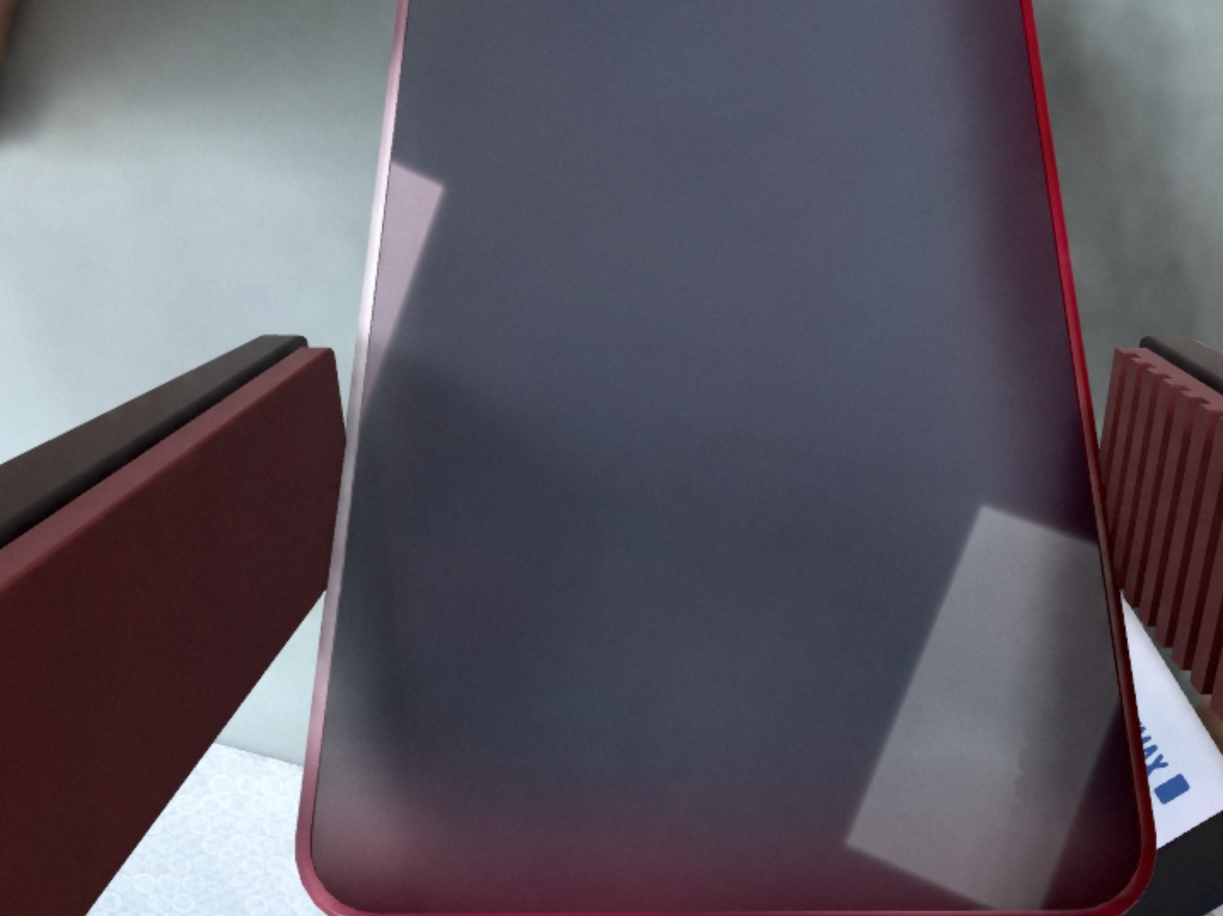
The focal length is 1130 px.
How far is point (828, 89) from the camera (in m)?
0.133
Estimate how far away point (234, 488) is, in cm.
8.8
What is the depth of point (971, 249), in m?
0.124
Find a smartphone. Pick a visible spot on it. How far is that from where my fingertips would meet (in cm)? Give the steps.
Where the fingertips would meet: at (721, 424), depth ≈ 12.4 cm
Smartphone: at (599, 394), depth ≈ 11.8 cm
Forward = object depth − fingertip depth = 11.8 − 12.4 = -0.6 cm
Right of the fingertips ≈ -1.3 cm
Down from the fingertips ≈ -0.2 cm
Distance = √(forward² + right² + down²) = √((-0.6)² + (-1.3)² + (-0.2)²) = 1.4 cm
